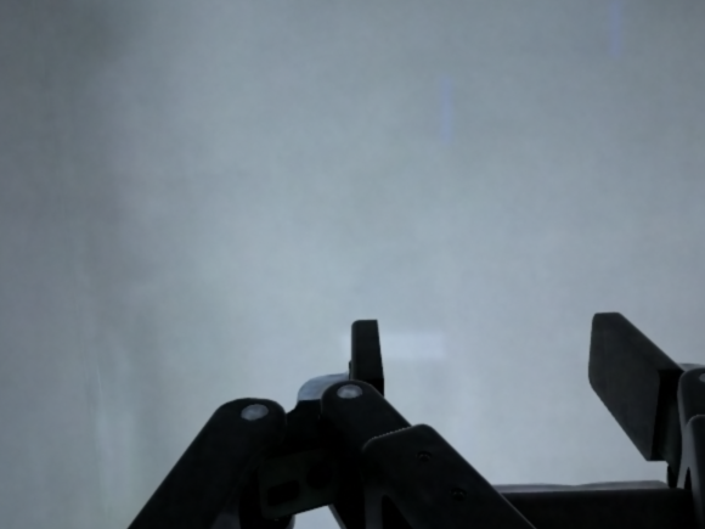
- What's farther from the viewpoint: the surface at <291, 515> or the surface at <588, 462>?
- It would be the surface at <588, 462>.
- Who's closer to the camera, the surface at <179, 58> or the surface at <141, 499>?
- The closer one is the surface at <179, 58>.
- Depth estimate for the surface at <426, 190>, please.
- That's 25.9 inches.
- Tell me if the surface at <33, 170> is beyond 50 inches from the camera. (yes/no)
- no
- Quick one: depth of the surface at <195, 129>?
- Roughly 29.1 inches from the viewpoint.
- how far the surface at <179, 58> from the surface at <426, 190>
- It comes to 13.8 inches.
